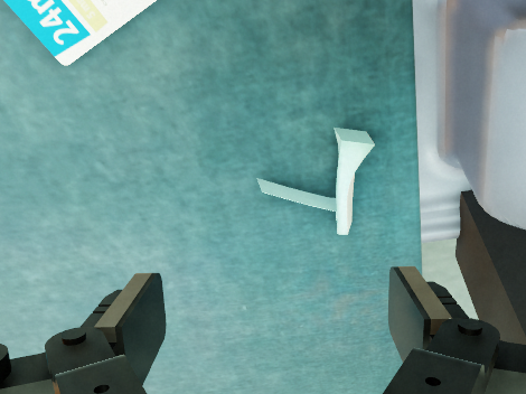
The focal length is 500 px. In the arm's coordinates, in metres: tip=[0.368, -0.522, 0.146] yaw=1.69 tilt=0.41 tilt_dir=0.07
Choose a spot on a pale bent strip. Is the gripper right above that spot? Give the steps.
Pale bent strip: pixel (280, 190)
Where the gripper would land: (282, 68)
Offset right in the picture ≈ -0.004 m
Offset up in the picture ≈ -0.083 m
Picture right, in the arm's axes = (cos(yaw), sin(yaw)) = (cos(1.69), sin(1.69)) = (-0.119, 0.993)
Picture up, in the arm's axes = (-sin(yaw), cos(yaw)) = (-0.993, -0.119)
Move = offset right × picture right + offset up × picture up = -0.004 × (-0.119, 0.993) + (-0.083) × (-0.993, -0.119) = (0.083, 0.006) m
Goal = tip + move = (0.368, -0.522) + (0.083, 0.006) = (0.451, -0.516) m
Distance to move = √(0.083² + 0.006²) = 0.083 m
Lined up (within 0.02 m)? 0.083 ≥ 0.02, so no
